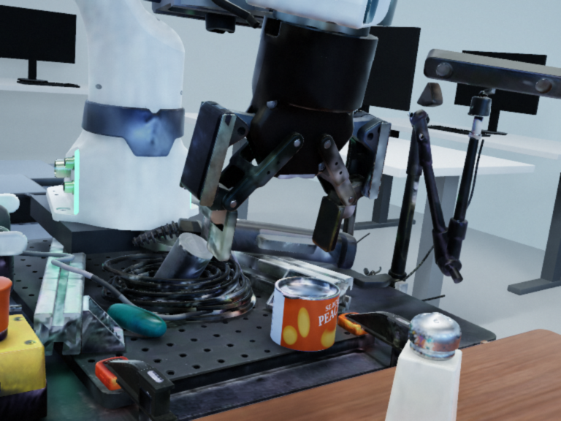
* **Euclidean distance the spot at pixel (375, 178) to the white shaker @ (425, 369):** 193 mm
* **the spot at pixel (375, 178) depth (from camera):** 483 mm
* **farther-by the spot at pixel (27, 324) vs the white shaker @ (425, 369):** 209 mm
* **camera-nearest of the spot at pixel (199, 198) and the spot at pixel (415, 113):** the spot at pixel (199, 198)
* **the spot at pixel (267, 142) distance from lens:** 423 mm
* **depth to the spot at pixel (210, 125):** 401 mm
